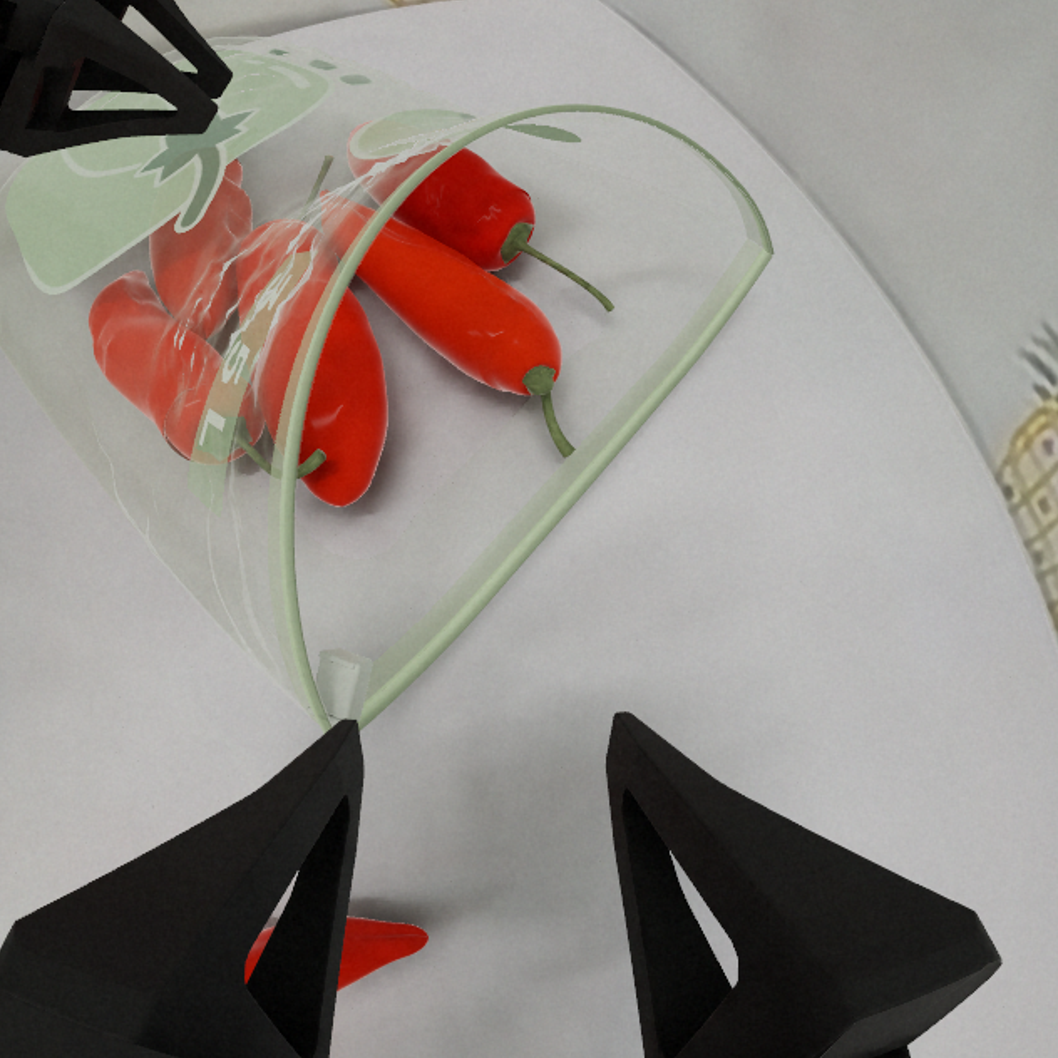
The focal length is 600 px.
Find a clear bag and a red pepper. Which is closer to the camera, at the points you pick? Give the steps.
Clear bag: pixel (220, 345), depth ≈ 13.5 cm
Red pepper: pixel (410, 260), depth ≈ 19.4 cm
Comparison: 13.5 < 19.4
Answer: clear bag
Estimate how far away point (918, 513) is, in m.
0.216
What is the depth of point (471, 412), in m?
0.218
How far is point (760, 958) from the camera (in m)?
0.045
